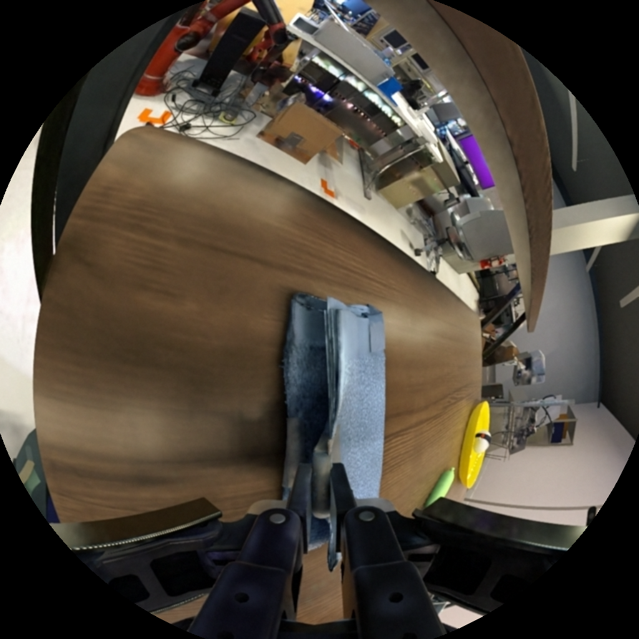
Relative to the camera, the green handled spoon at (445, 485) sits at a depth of 9.0 in.
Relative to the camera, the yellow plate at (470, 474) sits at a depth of 13.9 in.
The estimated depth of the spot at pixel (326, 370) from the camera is 5.0 in.
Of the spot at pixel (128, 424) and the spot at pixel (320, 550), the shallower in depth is the spot at pixel (128, 424).
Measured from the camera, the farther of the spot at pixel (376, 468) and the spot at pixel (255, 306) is the spot at pixel (376, 468).
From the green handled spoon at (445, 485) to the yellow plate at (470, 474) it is 9.0 in.
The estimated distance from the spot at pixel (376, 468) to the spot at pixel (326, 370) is 3.5 in.
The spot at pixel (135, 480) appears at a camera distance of 2.4 in.
